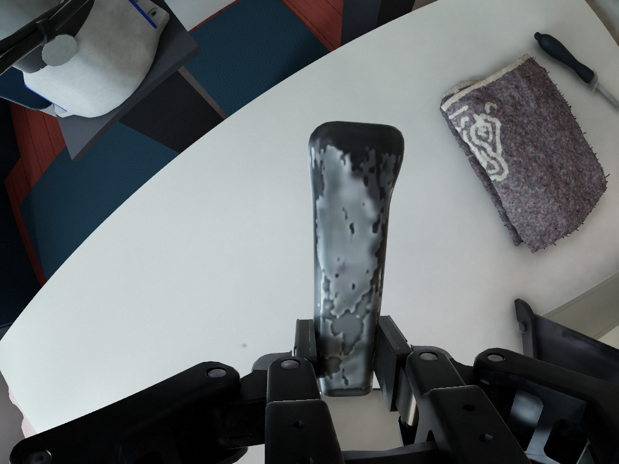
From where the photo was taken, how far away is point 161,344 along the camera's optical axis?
0.31 m

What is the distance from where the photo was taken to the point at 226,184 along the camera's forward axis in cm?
30.1

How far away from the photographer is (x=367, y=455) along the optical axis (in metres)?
0.05

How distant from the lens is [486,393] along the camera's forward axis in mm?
65

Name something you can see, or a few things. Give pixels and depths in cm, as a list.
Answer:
- sharpening steel (592, 77): 25.6 cm
- grey purple towel (530, 186): 24.2 cm

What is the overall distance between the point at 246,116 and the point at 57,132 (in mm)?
1454

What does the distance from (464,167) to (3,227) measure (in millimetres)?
1806

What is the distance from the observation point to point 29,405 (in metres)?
0.32

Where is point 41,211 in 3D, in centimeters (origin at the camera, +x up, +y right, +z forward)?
(9.6, -127.2, 111.1)

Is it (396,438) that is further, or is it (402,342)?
(396,438)

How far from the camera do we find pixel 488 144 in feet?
0.81

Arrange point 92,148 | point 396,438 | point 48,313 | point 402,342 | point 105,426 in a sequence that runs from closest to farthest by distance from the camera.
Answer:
point 105,426 → point 402,342 → point 396,438 → point 48,313 → point 92,148

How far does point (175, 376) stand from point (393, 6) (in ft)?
2.35

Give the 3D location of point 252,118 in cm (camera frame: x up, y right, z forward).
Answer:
(11.4, -5.7, 29.9)

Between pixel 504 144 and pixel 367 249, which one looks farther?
pixel 504 144

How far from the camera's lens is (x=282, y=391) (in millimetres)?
63

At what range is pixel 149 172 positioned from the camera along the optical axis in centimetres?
107.5

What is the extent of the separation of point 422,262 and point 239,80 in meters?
1.03
